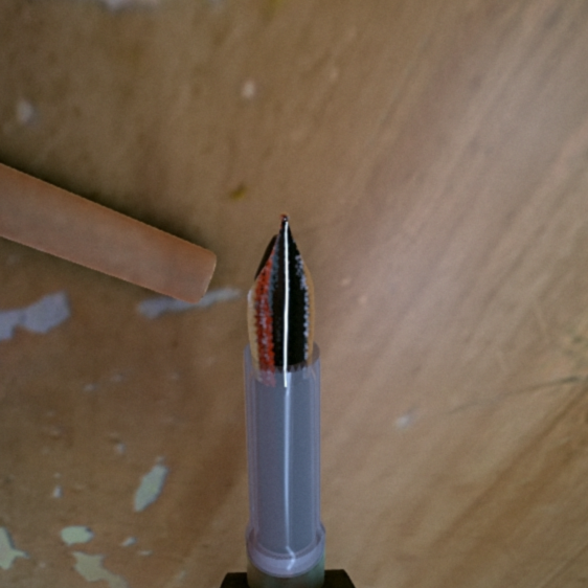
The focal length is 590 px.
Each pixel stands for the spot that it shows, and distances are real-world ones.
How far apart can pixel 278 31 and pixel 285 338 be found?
4.8cm

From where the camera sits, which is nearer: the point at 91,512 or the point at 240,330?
the point at 240,330

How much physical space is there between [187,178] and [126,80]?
0.057 feet

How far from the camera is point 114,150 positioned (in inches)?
3.69

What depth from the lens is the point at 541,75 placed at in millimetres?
92

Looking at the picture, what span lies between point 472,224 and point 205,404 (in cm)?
6.1

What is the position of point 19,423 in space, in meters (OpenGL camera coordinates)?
(-0.055, -0.026, -0.118)

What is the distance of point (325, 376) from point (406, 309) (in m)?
0.021

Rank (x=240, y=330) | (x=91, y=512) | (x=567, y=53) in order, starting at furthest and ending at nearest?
(x=91, y=512) > (x=240, y=330) > (x=567, y=53)

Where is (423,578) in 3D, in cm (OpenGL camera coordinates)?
(3.2, -7.0, -14.6)

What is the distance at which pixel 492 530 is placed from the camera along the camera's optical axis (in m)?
0.139

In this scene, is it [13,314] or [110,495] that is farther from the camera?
[110,495]

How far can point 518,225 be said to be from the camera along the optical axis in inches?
4.07

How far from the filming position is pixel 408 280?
0.107 metres

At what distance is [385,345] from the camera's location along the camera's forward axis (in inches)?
4.48

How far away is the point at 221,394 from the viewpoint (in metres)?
0.117

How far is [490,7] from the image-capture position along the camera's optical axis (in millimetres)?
87
